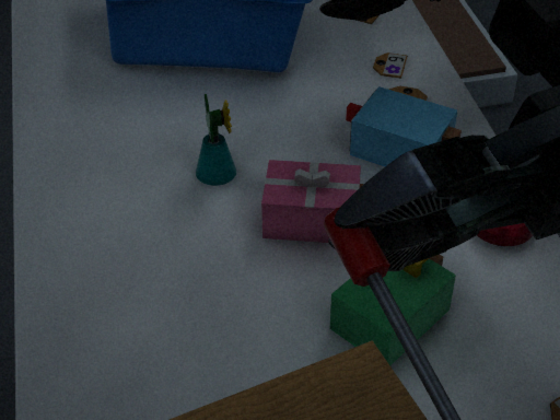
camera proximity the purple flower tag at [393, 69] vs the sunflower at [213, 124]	the sunflower
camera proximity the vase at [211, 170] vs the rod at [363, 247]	the rod
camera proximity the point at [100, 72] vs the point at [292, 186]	the point at [292, 186]
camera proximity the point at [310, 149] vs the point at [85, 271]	the point at [85, 271]
